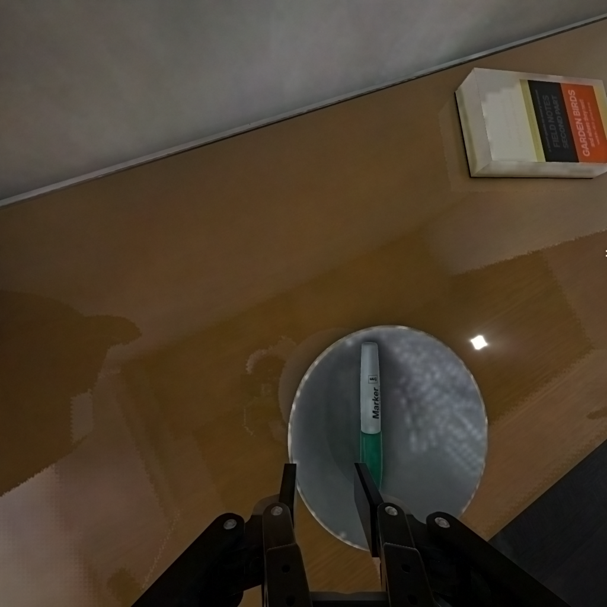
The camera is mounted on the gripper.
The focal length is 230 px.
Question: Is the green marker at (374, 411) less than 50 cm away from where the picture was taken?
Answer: yes

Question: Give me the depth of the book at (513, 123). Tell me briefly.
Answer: Looks like 30.3 cm.

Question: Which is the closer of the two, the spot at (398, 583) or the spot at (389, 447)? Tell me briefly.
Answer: the spot at (398, 583)

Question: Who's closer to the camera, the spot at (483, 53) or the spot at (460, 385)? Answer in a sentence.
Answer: The spot at (460, 385) is closest.

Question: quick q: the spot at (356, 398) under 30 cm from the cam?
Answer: yes

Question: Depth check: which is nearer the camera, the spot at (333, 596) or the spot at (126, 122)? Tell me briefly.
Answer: The spot at (333, 596), I think.

